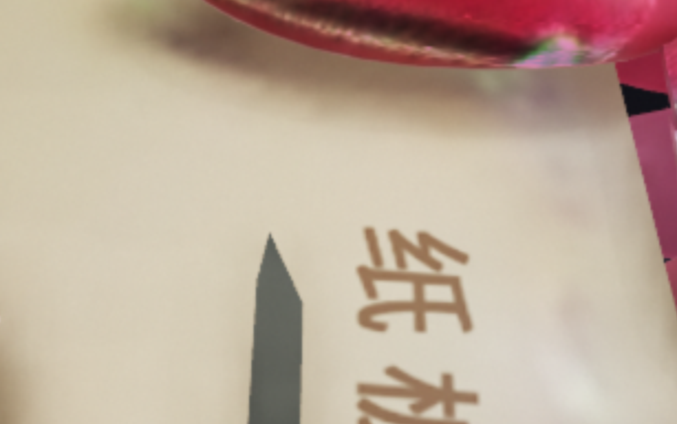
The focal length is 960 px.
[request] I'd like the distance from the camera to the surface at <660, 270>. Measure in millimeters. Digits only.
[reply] 227
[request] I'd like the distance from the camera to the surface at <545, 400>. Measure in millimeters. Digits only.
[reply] 208
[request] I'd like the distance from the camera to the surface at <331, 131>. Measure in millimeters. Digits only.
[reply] 236
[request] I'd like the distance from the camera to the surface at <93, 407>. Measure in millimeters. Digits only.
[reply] 196
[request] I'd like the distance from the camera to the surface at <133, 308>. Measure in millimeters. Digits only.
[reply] 208
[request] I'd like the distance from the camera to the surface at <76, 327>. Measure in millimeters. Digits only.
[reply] 204
